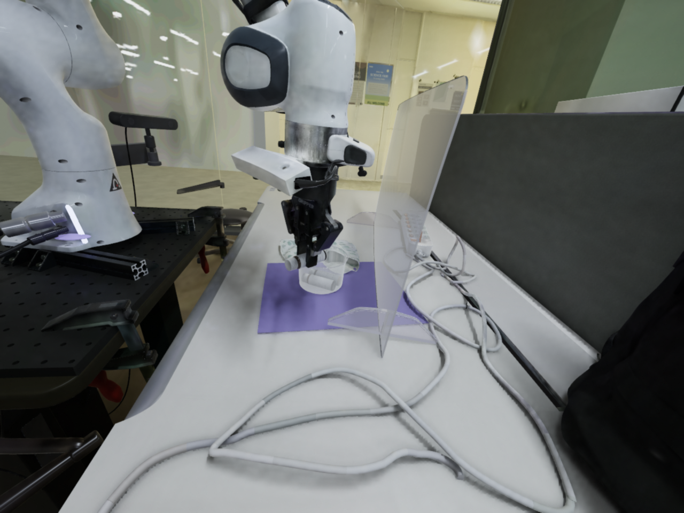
[request] Does the camera see the light grey cable located at (295, 420) from a shorter distance than the clear divider panel located at (393, 230)? Return a boolean.
[reply] true
[request] Is the spot at pixel (662, 258) more than 70 cm from where the picture was taken? Return a boolean.
[reply] false
[request] In the actual world, the clear divider panel located at (393, 230) is how far from the spot at pixel (173, 460), in centimeters? No need to be exact. Use a full sentence.
[reply] A string stretched from the clear divider panel located at (393, 230) to the spot at pixel (173, 460) would measure 46 cm.
[request] how far apart the spot at pixel (49, 48) and the light grey cable located at (295, 420)
Measure in centimeters. No need to be exact. Use a full sentence.
[reply] The spot at pixel (49, 48) and the light grey cable located at (295, 420) are 66 cm apart.
